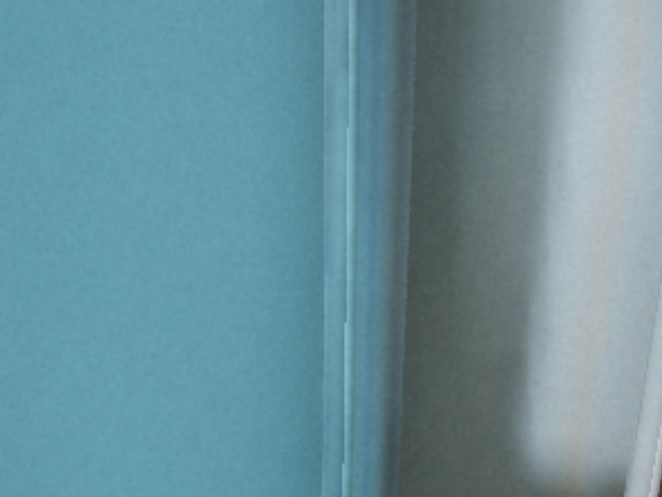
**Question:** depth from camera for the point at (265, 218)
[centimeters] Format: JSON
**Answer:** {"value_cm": 13}

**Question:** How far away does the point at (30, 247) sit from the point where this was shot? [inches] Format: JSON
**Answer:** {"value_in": 6}

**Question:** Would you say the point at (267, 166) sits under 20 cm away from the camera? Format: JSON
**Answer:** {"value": true}

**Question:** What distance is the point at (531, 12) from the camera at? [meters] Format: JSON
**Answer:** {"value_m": 0.12}

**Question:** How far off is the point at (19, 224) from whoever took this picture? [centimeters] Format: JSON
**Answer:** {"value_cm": 15}

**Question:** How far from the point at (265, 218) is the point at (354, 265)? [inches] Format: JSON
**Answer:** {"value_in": 1}

